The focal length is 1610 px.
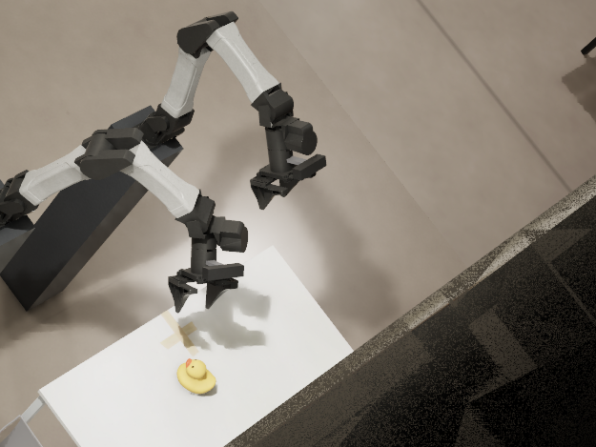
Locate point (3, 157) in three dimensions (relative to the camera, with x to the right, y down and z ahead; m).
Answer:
(-0.869, -0.194, 4.736)

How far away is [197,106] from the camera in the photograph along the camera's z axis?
521.5 centimetres

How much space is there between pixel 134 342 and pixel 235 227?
43.3cm

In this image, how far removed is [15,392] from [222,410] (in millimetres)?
863

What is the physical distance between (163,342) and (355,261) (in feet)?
5.099

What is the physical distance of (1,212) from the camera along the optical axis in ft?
11.750

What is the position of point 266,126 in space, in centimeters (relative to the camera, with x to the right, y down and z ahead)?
(-7.1, -22.0, 363.5)

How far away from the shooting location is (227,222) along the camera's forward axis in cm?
349.7

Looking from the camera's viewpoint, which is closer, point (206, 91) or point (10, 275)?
point (10, 275)

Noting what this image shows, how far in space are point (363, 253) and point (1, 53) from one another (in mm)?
1328

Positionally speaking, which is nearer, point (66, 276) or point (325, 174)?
point (66, 276)

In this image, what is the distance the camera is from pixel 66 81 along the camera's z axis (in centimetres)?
499.4

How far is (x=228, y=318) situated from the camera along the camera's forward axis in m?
3.891

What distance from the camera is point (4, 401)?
4.348 metres

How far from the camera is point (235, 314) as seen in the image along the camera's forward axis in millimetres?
3908

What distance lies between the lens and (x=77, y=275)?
466.4 cm

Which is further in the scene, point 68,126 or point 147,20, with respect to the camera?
point 147,20

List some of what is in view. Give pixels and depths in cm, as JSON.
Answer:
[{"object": "yellow duck toy", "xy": [197, 374], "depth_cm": 369.5}]
